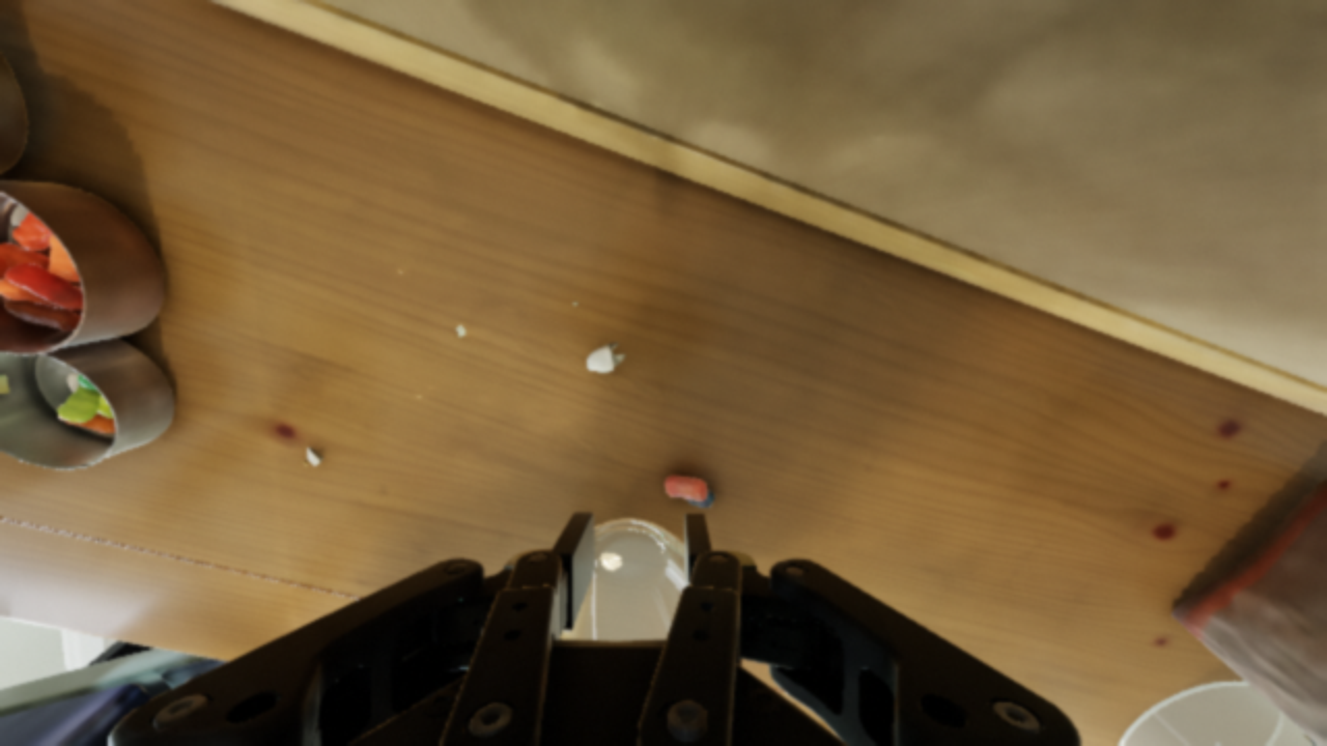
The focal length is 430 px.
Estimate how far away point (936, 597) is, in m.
0.294
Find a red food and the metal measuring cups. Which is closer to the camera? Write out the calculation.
Red food: pixel (36, 276), depth ≈ 19.1 cm
Metal measuring cups: pixel (36, 376), depth ≈ 21.8 cm
Compare the depths: 19.1 < 21.8
Closer to the camera: red food
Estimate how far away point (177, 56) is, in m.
0.181
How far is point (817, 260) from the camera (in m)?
0.218
